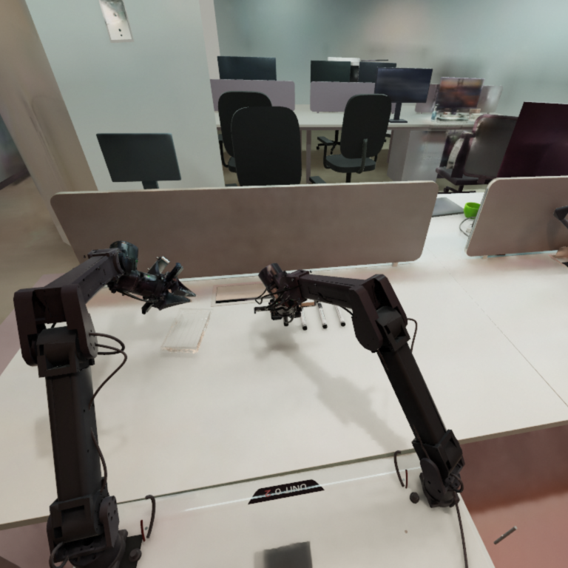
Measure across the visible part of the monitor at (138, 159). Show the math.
Actual size ≈ 20.5 cm
Endpoints: (138, 133), (138, 181)
Size in pixels = 181 − 133 = 48 px
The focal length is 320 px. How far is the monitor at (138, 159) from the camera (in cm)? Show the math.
Distance from the camera = focal length × actual size ÷ size in pixels = 320 × 20.5 ÷ 48 = 136.7 cm
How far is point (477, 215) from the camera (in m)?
1.24
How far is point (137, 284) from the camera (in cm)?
76.3
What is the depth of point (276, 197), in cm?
103.3
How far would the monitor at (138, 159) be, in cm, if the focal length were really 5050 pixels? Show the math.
Distance from the camera = focal length × actual size ÷ size in pixels = 5050 × 20.5 ÷ 48 = 2156.8 cm
